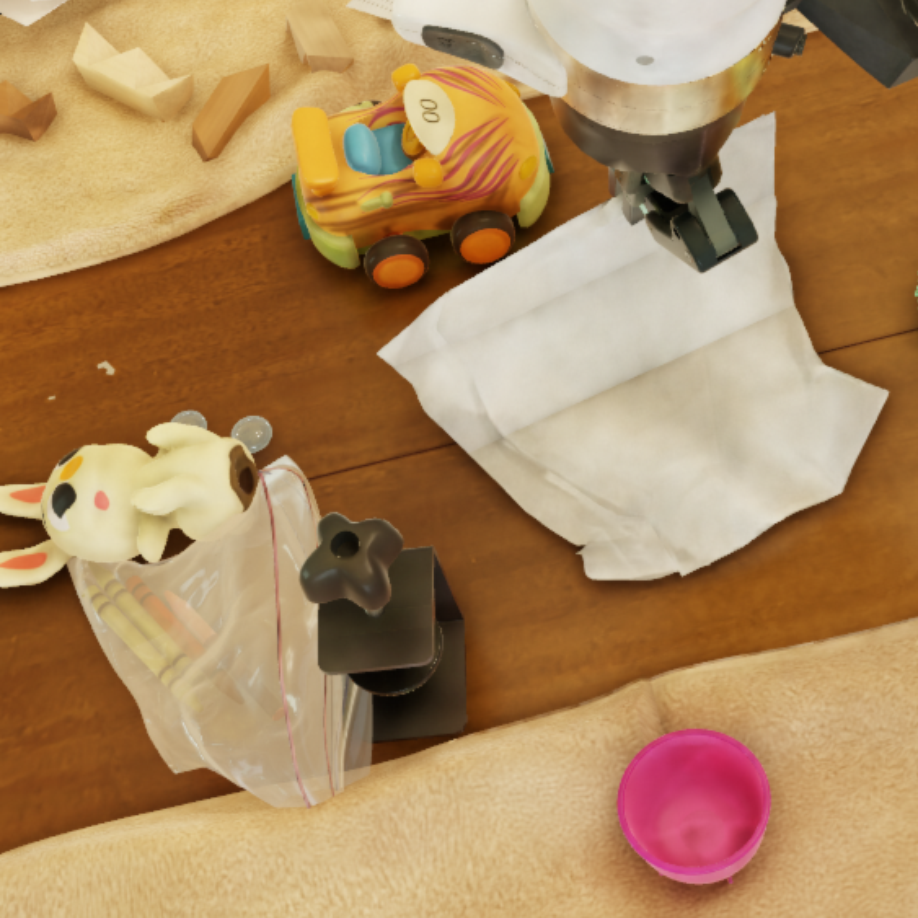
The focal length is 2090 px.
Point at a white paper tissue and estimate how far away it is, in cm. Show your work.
Position in the image: (592, 330)
Opposite edges: (569, 220), (746, 542)
Size in pixels = √((746 - 569)² + (542 - 220)²) = 367 px
True size ≈ 16.0 cm
Depth = focal length × true size / size in pixels = 2090 × 16.0 / 367 = 91.1 cm
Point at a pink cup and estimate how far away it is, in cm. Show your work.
Position in the image: (718, 829)
Opposite edges: (621, 780), (766, 828)
Size in pixels = √((766 - 621)² + (828 - 780)²) = 153 px
True size ≈ 6.0 cm
Depth = focal length × true size / size in pixels = 2090 × 6.0 / 153 = 82.0 cm
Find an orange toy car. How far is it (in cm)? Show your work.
Position in the image: (377, 196)
Opposite edges: (297, 205), (542, 137)
Size in pixels = √((542 - 297)² + (205 - 137)²) = 254 px
True size ≈ 12.3 cm
Depth = focal length × true size / size in pixels = 2090 × 12.3 / 254 = 101.2 cm
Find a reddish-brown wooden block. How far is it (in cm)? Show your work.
Position in the image: (219, 119)
Opposite edges: (194, 148), (267, 63)
Size in pixels = √((267 - 194)² + (148 - 63)²) = 112 px
True size ≈ 5.8 cm
Depth = focal length × true size / size in pixels = 2090 × 5.8 / 112 = 108.2 cm
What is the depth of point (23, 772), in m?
0.906
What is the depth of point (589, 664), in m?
0.887
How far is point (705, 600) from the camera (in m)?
0.893
